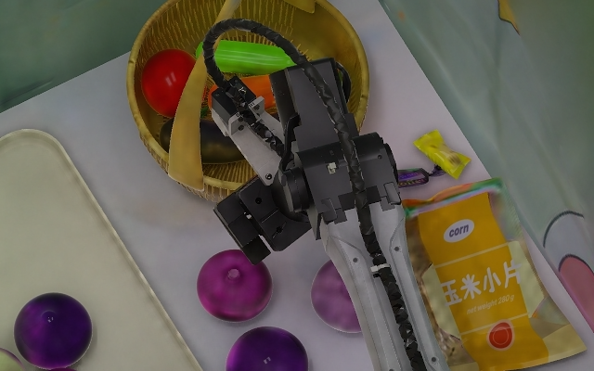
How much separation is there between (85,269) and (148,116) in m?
0.181

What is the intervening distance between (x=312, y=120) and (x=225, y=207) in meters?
0.155

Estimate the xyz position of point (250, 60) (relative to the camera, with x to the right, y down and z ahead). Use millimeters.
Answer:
(-50, -132, 1876)

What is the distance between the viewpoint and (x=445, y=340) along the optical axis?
1.760 meters

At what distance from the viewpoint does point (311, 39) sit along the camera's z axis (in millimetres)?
1915

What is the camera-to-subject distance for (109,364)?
5.827ft

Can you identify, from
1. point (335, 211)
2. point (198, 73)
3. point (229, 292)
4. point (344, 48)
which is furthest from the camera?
point (344, 48)

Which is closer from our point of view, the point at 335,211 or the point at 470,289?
the point at 335,211

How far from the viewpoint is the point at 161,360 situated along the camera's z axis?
1.779 m

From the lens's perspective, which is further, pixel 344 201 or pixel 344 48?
pixel 344 48

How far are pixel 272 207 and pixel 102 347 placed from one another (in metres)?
0.336

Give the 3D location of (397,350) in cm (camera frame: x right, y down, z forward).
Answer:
(7.5, 12.2, 131.1)

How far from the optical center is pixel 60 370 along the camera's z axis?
172.1 cm

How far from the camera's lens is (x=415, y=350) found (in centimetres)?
129.8

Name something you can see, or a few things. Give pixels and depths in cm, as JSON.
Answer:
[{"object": "yellow wrapped candy", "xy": [447, 156], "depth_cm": 186.1}, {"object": "magenta onion", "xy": [226, 273], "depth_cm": 175.7}, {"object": "dark purple onion", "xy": [62, 336], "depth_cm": 172.8}, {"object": "purple wrapped candy", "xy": [404, 177], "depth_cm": 185.3}]

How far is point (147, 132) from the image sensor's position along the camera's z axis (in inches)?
70.32

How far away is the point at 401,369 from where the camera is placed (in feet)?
4.287

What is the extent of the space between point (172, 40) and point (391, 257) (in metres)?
0.629
